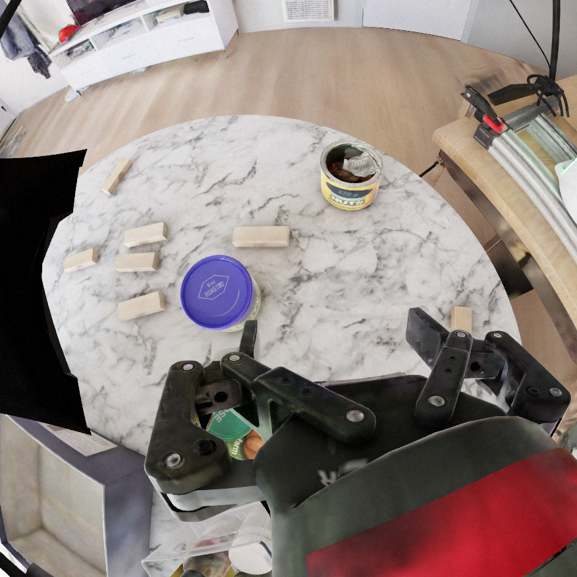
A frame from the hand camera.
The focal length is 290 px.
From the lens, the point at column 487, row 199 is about 47 centimetres away.
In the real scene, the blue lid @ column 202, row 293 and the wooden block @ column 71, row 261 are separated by 31 centimetres, point to point.
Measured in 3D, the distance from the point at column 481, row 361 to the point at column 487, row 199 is 51 centimetres.
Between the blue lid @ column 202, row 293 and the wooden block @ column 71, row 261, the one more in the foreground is the blue lid.
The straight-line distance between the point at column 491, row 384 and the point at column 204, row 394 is 13 centimetres.
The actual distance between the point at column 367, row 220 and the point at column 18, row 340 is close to 41 centimetres.
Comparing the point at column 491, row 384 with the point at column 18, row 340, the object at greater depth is the point at column 491, row 384.
